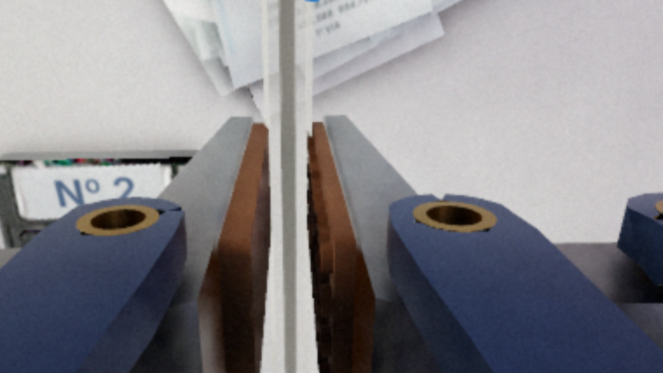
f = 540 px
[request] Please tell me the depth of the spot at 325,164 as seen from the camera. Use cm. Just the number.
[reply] 7.3
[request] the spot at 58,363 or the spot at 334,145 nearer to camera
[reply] spot at 58,363
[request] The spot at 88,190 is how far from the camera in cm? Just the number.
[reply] 21.9
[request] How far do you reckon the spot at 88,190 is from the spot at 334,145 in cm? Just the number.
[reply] 17.4
